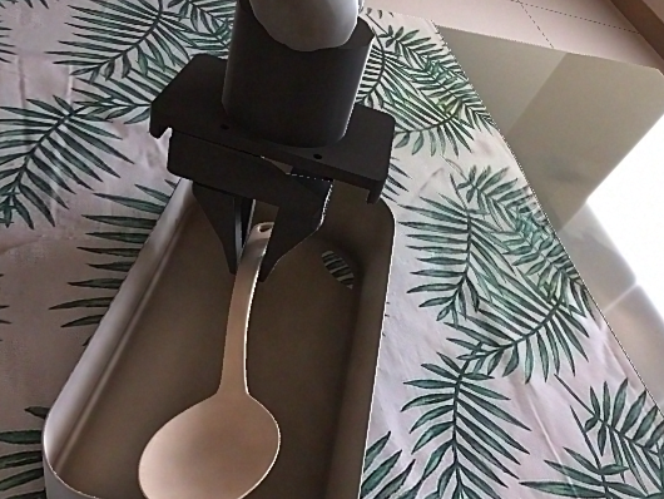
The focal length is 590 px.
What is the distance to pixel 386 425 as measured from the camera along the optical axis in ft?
1.10

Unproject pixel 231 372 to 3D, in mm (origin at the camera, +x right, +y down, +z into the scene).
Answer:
(-47, 58, 280)

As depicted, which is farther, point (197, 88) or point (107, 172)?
point (107, 172)

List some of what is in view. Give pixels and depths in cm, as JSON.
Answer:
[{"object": "beige spoon", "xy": [201, 464], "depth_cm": 25.2}]

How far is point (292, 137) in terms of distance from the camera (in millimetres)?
247

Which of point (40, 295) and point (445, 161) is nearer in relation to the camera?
point (40, 295)

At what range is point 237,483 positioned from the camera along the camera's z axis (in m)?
0.24

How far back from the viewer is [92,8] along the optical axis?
487 millimetres

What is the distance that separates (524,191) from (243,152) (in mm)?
351

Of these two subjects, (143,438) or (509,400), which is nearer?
(143,438)

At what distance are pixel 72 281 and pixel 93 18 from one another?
0.25 m

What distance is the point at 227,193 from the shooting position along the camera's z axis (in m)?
0.26

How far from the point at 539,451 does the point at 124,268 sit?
0.892 feet

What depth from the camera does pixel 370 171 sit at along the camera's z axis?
25.2cm

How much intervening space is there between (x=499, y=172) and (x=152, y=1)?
34.0 cm

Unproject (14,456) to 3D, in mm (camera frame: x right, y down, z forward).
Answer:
(-138, 91, 269)

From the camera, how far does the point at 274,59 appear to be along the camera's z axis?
8.93 inches

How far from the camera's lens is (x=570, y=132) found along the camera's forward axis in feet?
2.07
